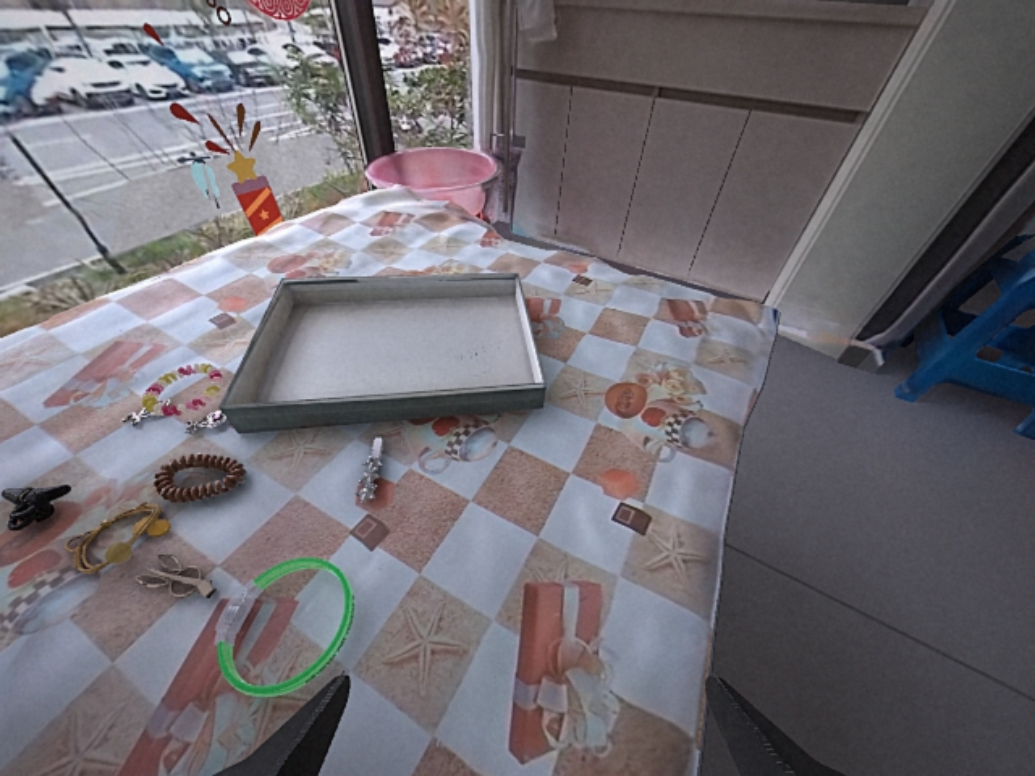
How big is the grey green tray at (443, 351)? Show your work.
Actual span ≈ 31.5 cm
Edges: (242, 357), (533, 333)
Span in the image = √((533 − 242)² + (357 − 333)²) = 292 px
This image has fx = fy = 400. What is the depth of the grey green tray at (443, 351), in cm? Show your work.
Distance from the camera = focal length × actual span / span in the image = 400 × 31.5 / 292 = 43.2 cm
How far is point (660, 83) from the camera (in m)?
1.29
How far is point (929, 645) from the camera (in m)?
0.74
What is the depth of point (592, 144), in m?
1.50
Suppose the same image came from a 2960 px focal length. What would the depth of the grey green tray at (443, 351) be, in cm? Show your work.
Distance from the camera = focal length × actual span / span in the image = 2960 × 31.5 / 292 = 319.3 cm
